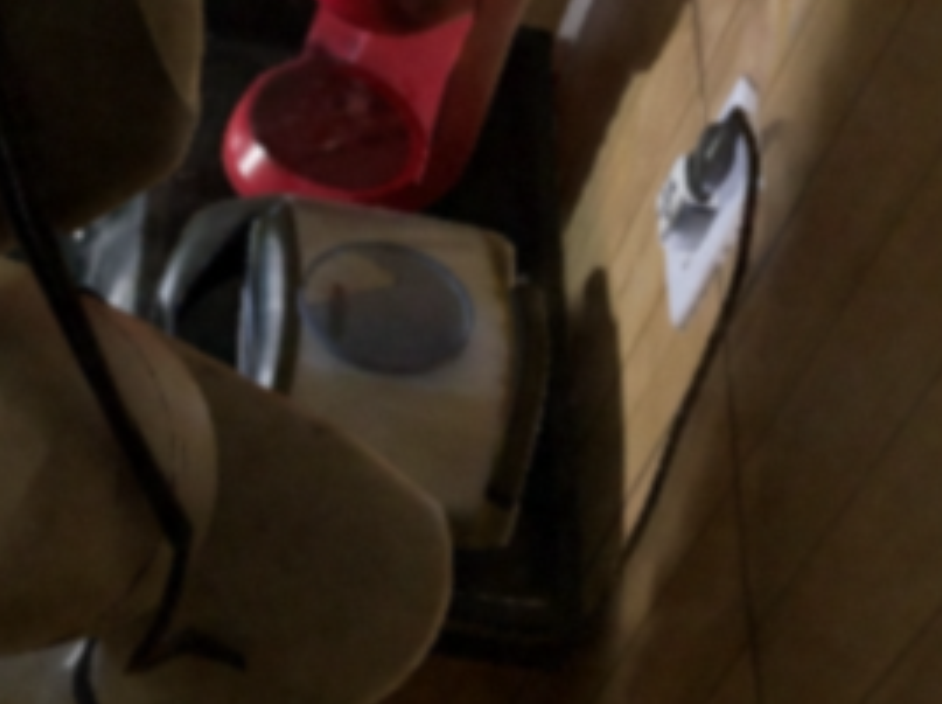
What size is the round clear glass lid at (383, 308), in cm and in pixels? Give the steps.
Actual size ≈ 10.7 cm
Edges: (297, 308), (471, 308)
Apparent size = 471 - 297 = 174 px
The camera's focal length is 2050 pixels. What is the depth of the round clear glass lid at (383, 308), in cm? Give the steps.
Depth = focal length × actual size / apparent size = 2050 × 10.7 / 174 = 126.1 cm
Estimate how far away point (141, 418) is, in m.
0.547
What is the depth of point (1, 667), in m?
0.844
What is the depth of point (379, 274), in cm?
120.8
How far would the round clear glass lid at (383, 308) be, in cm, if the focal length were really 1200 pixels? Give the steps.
Depth = focal length × actual size / apparent size = 1200 × 10.7 / 174 = 73.8 cm
